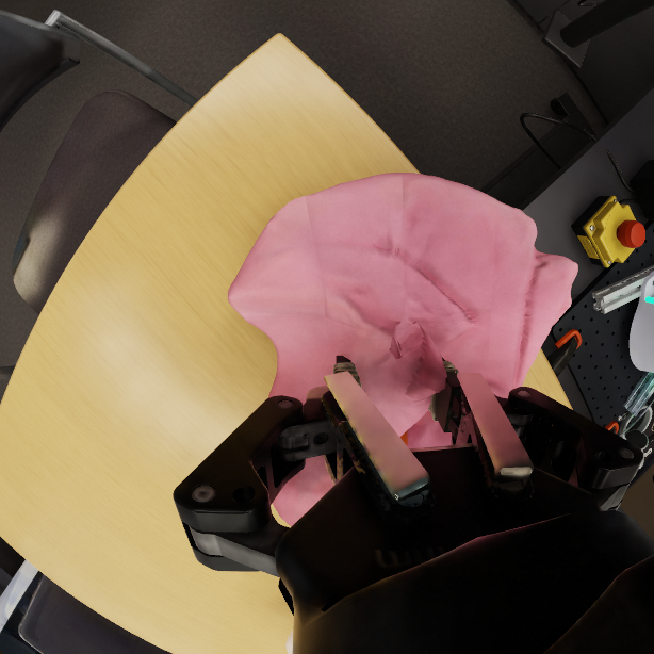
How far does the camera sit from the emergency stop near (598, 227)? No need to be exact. ~33cm
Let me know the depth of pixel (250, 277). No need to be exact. ~17cm
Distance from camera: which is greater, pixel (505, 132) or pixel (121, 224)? pixel (505, 132)
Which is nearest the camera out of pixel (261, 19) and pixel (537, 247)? pixel (537, 247)
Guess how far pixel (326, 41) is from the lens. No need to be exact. ~99cm
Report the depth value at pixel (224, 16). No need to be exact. ~94cm
